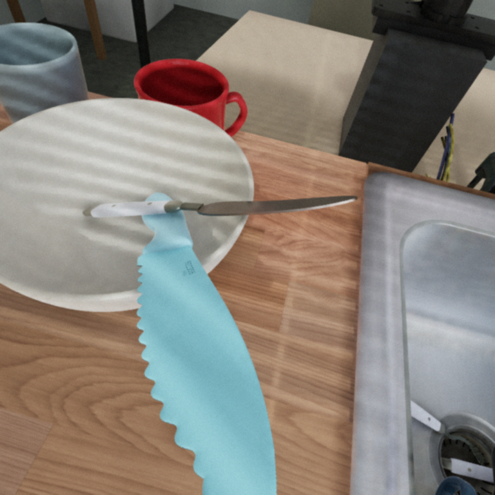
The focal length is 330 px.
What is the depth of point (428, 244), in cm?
37.9
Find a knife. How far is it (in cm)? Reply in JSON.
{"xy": [159, 209], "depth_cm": 24.9}
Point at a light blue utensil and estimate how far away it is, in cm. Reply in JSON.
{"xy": [213, 364], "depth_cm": 11.7}
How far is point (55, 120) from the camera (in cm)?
27.0
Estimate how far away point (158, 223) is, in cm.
23.9
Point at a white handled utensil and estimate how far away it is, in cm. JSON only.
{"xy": [419, 413], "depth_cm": 39.8}
